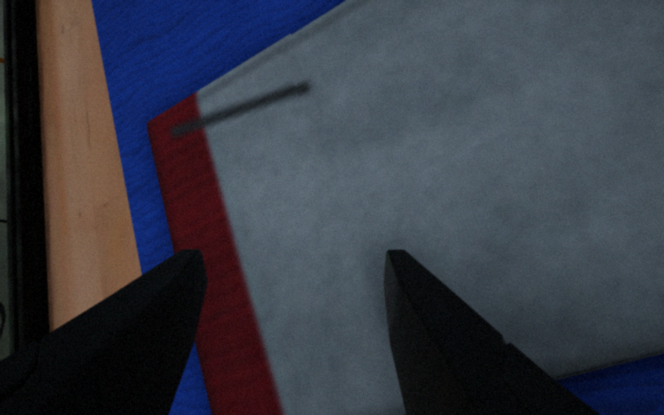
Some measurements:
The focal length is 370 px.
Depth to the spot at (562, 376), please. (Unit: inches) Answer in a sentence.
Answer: The spot at (562, 376) appears at a camera distance of 4.4 in.
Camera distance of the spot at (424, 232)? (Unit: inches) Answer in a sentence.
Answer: The distance from the camera to the spot at (424, 232) is 5.0 in.
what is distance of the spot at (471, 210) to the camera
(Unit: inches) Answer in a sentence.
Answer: The z-distance from the camera to the spot at (471, 210) is 4.8 in.
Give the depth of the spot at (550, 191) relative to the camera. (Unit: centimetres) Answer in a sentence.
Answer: Measured from the camera, the spot at (550, 191) is 11.5 cm away.
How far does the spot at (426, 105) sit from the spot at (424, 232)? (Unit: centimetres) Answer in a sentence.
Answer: distance from the spot at (424, 232) to the spot at (426, 105) is roughly 4.6 cm
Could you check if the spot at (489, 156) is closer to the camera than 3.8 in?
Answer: No
